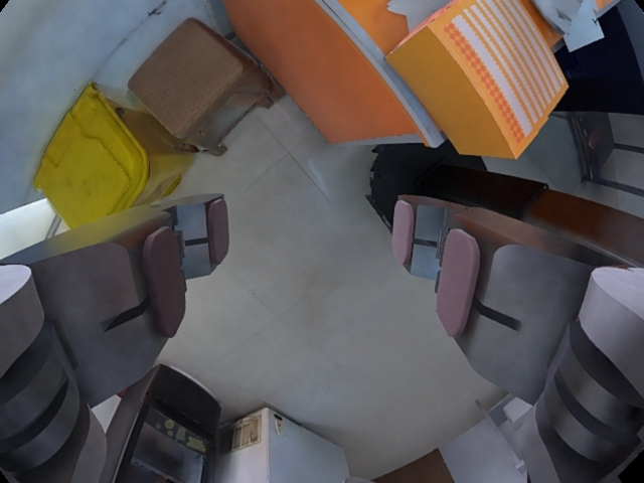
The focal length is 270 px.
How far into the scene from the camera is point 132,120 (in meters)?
0.672

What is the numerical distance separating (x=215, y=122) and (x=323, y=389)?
171.2cm

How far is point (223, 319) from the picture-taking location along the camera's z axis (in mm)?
1388

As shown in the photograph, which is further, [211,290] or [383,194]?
[211,290]

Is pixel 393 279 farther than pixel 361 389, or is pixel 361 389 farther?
pixel 361 389

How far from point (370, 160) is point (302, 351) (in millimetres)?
1124

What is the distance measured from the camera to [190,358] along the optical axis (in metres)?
1.459

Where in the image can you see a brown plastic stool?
(177, 78)

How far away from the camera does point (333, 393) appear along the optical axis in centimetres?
168.4

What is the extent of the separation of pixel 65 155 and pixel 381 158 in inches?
42.28

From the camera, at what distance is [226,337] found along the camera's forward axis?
4.690ft

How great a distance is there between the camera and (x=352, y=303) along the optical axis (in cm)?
144.3

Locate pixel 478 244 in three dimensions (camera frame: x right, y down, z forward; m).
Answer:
(0.039, 0.001, 0.061)

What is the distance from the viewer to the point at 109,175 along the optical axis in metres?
0.572

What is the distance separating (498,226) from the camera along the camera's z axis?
6.4cm

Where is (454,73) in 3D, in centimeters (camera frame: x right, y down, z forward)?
(13.4, -17.0, 21.8)

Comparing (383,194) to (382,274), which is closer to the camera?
(383,194)

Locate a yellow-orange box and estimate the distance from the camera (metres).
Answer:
(496, 118), 0.222 metres

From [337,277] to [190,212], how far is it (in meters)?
1.295
